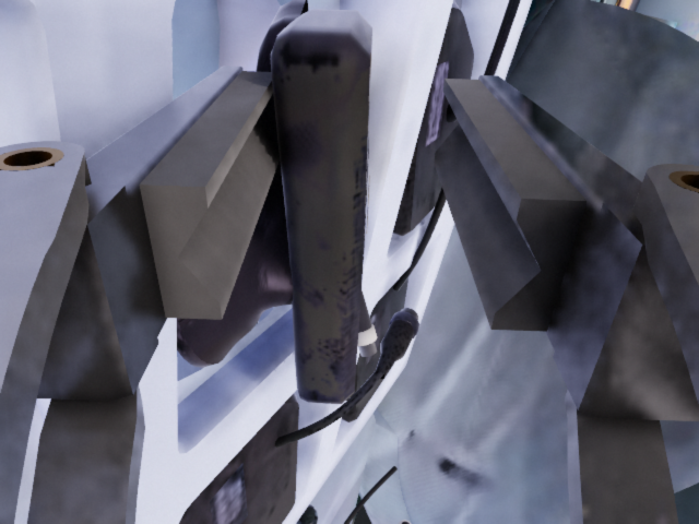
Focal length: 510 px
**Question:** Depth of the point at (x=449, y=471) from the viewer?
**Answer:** approximately 72.2 centimeters

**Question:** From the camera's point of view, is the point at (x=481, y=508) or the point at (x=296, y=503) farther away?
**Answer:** the point at (x=481, y=508)

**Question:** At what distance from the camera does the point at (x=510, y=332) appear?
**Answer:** approximately 61.7 centimeters

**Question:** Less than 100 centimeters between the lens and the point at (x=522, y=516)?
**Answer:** yes

